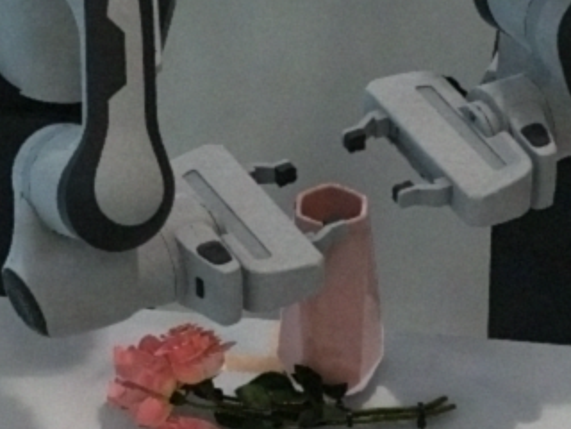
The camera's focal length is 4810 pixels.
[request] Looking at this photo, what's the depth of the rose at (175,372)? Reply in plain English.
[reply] It's 4.31 meters away.
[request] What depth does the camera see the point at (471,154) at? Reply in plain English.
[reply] Looks like 4.29 meters.
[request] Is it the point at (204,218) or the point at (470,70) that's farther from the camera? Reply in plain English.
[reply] The farther one is the point at (470,70).
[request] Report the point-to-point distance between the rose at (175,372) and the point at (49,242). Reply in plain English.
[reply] Straight line: 0.22 meters.
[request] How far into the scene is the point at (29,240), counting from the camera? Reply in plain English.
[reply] I'd say 4.15 meters.
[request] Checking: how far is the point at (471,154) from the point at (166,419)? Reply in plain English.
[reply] That's roughly 0.37 meters.
